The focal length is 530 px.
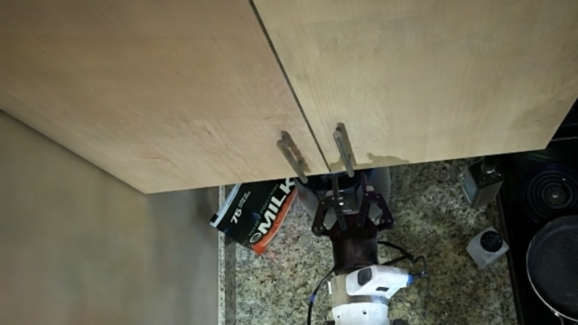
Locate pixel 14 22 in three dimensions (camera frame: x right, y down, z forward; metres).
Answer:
(-0.290, -0.149, 0.566)

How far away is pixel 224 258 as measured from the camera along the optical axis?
1.573 m

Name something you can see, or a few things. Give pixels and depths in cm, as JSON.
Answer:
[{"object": "dark oil bottle", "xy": [479, 190], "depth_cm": 139.3}, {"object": "clear bottle", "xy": [473, 245], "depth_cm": 141.2}]

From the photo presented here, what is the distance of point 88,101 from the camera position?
74.1 centimetres

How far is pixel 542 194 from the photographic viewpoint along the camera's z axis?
1.480 metres

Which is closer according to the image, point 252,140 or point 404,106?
point 404,106

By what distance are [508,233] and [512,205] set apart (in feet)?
0.274

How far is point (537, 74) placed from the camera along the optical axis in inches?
28.62

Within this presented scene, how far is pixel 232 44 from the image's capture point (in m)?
0.624

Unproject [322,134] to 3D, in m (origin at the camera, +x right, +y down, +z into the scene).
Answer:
(0.057, -0.046, 0.894)

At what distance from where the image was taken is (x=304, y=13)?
57.7 cm

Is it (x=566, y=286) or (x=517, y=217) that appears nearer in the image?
(x=566, y=286)

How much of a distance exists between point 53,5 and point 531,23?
52.2cm

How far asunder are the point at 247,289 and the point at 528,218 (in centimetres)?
84.0

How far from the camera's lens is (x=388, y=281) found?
2.567 feet

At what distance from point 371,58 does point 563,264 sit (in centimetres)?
104.2

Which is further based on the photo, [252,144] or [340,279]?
[252,144]

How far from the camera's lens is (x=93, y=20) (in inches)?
22.38
